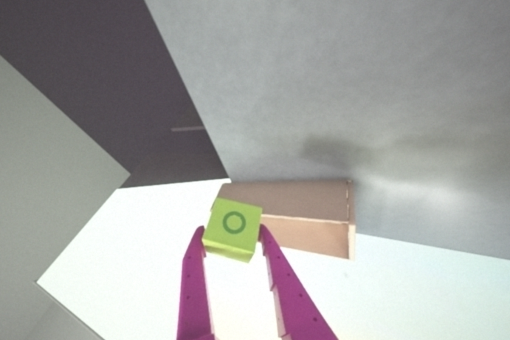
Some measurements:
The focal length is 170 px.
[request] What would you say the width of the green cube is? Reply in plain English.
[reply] The width of the green cube is 3.0 cm.
